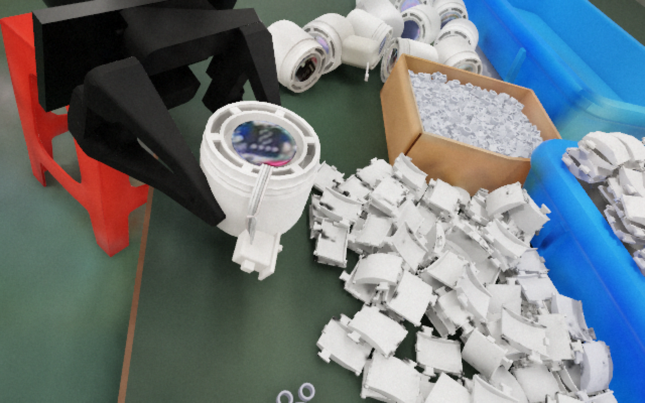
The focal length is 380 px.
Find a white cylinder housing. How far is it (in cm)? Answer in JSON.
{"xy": [249, 147], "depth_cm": 16.7}
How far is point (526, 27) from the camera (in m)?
0.481
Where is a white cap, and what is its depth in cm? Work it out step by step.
Location: (343, 209)
Endpoints: (321, 198), (360, 215)
Size in pixels = sqrt((360 - 321)^2 + (215 - 198)^2) = 43 px
Real size ≈ 3.1 cm
Distance = focal length * real size / size in pixels = 380 * 3.1 / 43 = 27.4 cm
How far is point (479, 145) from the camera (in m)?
0.330
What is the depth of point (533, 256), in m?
0.303
